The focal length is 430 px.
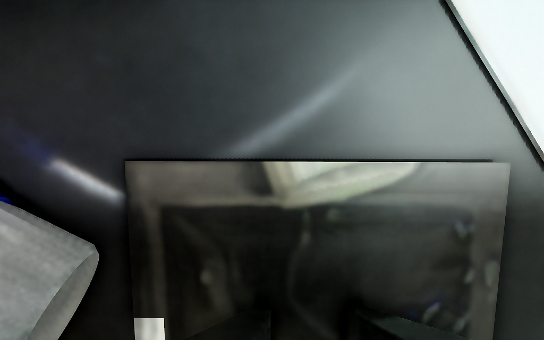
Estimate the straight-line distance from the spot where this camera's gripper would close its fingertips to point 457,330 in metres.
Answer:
0.034

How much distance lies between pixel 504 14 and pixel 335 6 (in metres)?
0.034

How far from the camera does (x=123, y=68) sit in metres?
0.093

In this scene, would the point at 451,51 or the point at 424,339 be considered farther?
the point at 451,51

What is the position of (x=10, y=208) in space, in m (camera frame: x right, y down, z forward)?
(-0.051, 0.007, 0.084)

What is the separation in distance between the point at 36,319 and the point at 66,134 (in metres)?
0.041

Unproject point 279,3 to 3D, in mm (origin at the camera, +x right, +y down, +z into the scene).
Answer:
(2, -35, 91)

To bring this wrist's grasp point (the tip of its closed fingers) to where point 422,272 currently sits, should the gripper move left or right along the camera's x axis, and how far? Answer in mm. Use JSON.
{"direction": "right", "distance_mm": 25}

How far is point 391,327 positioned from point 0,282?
0.212 ft

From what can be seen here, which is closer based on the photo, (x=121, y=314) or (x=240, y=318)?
(x=240, y=318)

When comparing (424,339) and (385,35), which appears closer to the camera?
(424,339)

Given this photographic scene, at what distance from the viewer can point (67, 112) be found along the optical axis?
0.311 ft

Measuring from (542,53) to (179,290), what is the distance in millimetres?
92

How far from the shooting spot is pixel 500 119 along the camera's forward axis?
3.73 inches

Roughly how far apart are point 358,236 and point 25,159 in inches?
2.97

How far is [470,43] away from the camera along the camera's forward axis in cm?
9.2

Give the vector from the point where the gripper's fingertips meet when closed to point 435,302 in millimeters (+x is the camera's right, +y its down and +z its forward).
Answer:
(28, -4, 0)

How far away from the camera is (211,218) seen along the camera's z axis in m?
0.094

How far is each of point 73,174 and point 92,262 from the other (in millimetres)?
21

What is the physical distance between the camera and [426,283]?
0.095 meters

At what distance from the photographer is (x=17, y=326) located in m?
0.070

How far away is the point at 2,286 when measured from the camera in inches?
2.81

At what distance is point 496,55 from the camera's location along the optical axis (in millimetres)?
89

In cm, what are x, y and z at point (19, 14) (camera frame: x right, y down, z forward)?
(-5.3, -3.3, 9.1)
